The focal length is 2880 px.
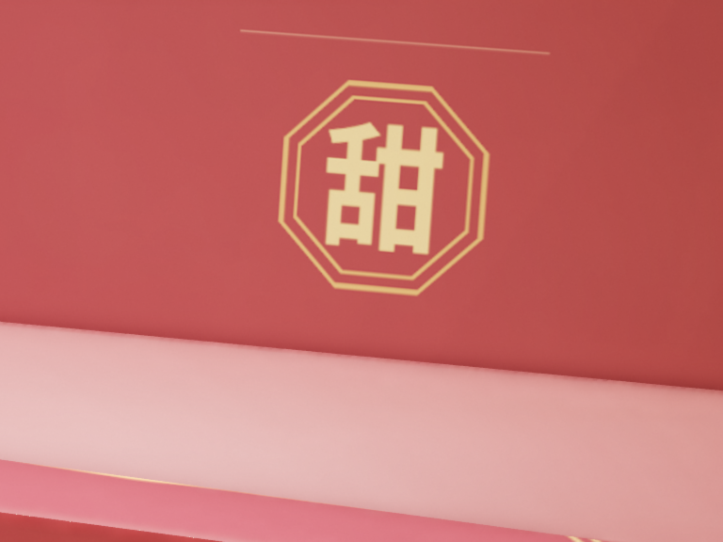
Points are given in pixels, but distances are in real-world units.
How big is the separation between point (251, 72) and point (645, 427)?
3.24 inches

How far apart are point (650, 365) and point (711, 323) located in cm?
1.1

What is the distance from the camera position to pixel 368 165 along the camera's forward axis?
1.466 ft

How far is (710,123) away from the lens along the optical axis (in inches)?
17.17

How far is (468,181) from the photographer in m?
0.444

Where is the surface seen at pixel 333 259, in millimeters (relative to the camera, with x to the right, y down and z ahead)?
(-4, -2, 449)

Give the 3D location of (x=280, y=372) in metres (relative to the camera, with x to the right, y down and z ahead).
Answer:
(-0.013, 0.016, 0.449)

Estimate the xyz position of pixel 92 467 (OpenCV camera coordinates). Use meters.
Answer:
(-0.041, 0.030, 0.443)

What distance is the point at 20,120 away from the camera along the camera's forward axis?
0.457m

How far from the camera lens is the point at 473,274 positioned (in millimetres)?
445

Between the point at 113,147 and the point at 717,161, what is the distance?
0.095 m

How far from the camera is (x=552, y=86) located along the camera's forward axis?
0.440 m

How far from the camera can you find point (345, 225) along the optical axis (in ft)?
1.471

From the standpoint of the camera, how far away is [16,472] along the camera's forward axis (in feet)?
1.449

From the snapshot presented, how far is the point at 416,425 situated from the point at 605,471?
0.099 feet

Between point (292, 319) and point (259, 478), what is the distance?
0.028 metres

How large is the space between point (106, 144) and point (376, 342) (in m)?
0.053

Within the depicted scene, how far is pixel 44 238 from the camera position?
458mm
